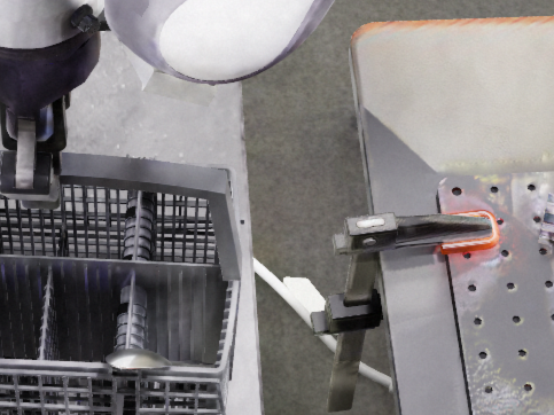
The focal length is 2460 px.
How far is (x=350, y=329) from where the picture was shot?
168.7 centimetres

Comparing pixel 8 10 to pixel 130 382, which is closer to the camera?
pixel 8 10

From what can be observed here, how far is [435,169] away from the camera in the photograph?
5.479 ft

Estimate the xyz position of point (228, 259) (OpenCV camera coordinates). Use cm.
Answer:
(-2.8, 3.1, 144.7)

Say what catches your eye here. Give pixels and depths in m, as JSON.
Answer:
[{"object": "spoon", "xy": [139, 355], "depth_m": 1.405}]

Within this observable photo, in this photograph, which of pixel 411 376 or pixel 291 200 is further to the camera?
pixel 291 200

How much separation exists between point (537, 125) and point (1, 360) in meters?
0.46

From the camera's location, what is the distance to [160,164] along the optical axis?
139.5 centimetres

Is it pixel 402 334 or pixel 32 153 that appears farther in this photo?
pixel 402 334

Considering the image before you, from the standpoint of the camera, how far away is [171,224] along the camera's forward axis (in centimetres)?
163.7

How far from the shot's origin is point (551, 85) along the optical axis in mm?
1715

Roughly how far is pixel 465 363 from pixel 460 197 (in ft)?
0.42

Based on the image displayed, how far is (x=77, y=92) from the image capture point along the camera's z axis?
5.551ft

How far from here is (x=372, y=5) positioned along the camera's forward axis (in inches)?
117.12

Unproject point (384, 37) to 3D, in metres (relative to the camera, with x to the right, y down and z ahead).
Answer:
(0.076, -0.120, 1.731)

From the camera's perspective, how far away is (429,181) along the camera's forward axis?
1.66m

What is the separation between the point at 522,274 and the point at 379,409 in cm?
107.0

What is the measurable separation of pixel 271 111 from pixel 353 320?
1218mm
